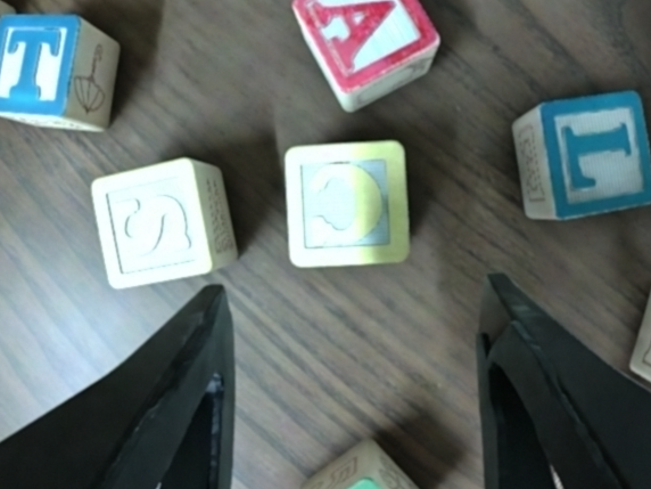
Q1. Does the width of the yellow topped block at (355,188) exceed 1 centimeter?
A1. yes

